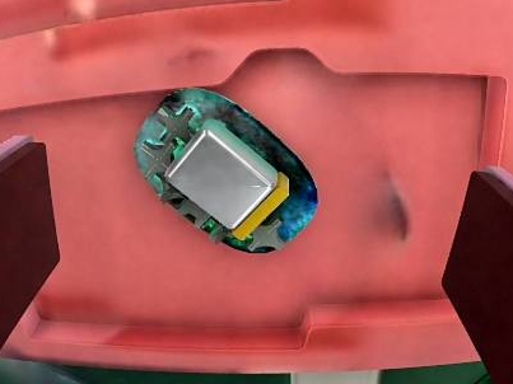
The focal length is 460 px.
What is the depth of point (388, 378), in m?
0.188
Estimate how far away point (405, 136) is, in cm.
11.7
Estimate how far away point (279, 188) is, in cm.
11.4
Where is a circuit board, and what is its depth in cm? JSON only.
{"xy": [245, 162], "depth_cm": 11.2}
